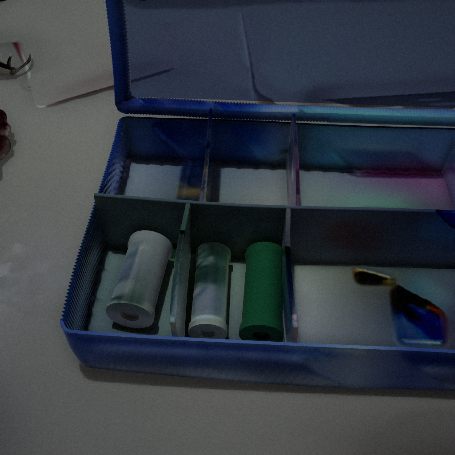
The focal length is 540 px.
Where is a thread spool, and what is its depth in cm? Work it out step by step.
Pixel: (122, 305)
Opposite edges: (125, 326), (157, 232)
Size in the image = sqrt((157 - 125)^2 + (326 - 232)^2) = 99 px
Real size ≈ 4.0 cm
Distance = focal length * real size / size in the image = 540 * 4.0 / 99 = 21.8 cm
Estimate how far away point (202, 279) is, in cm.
21.3
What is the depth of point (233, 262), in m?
0.235
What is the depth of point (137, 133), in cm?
26.6
